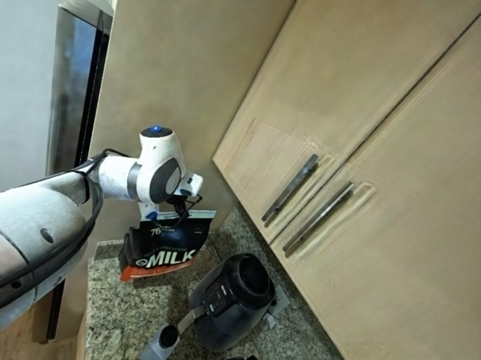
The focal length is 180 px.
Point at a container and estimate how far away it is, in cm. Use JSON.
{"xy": [167, 333], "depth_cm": 56.6}
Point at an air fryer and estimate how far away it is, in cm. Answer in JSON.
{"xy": [242, 276], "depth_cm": 67.4}
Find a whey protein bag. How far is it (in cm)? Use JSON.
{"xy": [163, 247], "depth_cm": 67.3}
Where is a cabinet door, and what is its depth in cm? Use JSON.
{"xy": [324, 70], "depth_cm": 42.0}
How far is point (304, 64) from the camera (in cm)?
46.1
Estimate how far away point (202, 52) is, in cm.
47.9
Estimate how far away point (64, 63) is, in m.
0.40
